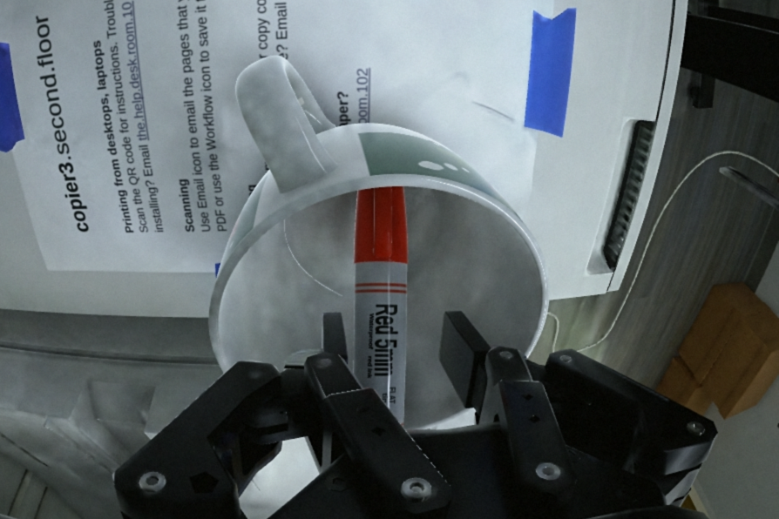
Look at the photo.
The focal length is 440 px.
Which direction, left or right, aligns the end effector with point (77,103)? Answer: left
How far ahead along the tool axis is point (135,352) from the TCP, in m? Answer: approximately 0.076 meters
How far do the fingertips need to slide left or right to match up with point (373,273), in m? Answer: 0.006 meters to the left
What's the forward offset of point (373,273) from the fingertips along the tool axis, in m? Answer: approximately 0.011 meters
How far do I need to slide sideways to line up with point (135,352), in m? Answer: 0.141 meters to the left
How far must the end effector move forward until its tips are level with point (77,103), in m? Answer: approximately 0.044 meters
